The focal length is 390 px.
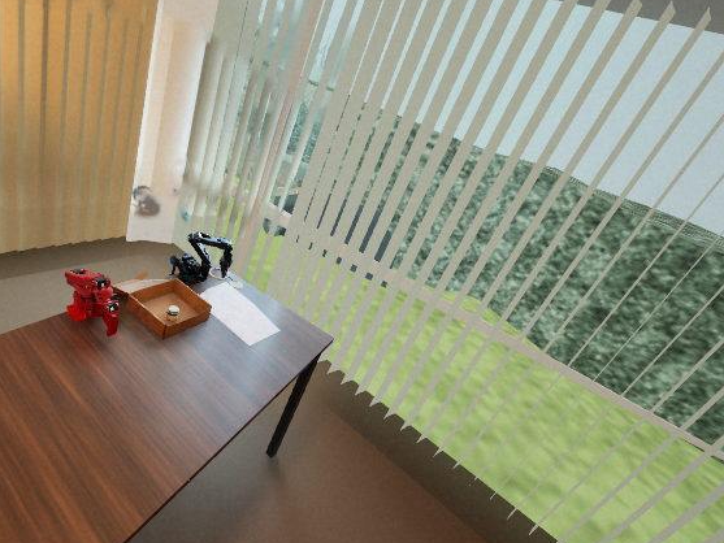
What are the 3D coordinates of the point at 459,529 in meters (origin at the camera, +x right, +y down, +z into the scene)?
(0.461, 1.296, 2.072)

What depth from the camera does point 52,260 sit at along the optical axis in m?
2.422

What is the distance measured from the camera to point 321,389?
249.5cm

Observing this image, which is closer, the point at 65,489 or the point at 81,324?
the point at 65,489

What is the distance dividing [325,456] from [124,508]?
4.531 ft

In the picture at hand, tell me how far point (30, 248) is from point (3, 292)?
1.774ft

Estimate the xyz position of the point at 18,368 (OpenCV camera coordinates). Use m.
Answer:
(-0.953, 0.273, 0.957)

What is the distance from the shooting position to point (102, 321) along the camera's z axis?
4.003 ft

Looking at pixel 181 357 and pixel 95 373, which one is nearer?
pixel 95 373

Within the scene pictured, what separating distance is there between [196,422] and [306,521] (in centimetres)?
98.1

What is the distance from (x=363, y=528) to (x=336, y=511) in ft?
0.461

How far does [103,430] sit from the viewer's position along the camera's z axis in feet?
3.044

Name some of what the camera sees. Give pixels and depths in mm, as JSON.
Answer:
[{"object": "cardboard box", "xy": [147, 303], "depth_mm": 1386}, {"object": "white paper sheet", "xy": [246, 317], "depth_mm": 1567}]

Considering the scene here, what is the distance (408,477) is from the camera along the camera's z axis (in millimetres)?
2206

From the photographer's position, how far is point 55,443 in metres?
0.850

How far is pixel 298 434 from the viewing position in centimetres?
211.7

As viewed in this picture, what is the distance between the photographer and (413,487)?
2163mm

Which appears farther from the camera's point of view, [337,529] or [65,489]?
[337,529]
